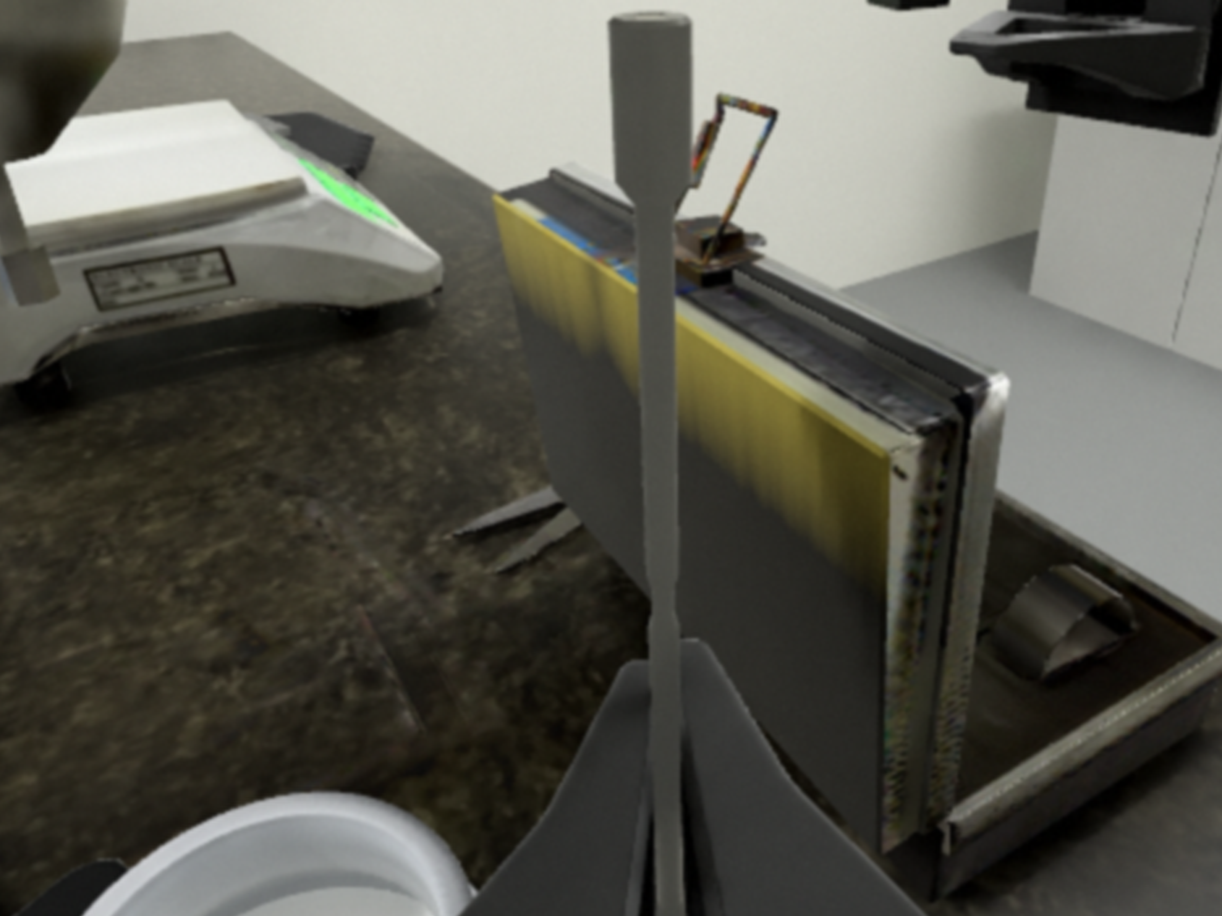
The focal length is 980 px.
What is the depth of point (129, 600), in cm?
41.7
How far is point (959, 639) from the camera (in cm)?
22.5
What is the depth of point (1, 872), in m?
0.305
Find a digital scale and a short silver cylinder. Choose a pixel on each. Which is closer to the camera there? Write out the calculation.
Digital scale: at (351, 247), depth ≈ 61.2 cm
Short silver cylinder: at (1021, 621), depth ≈ 32.0 cm
Compare the depths: 32.0 < 61.2
Closer to the camera: short silver cylinder
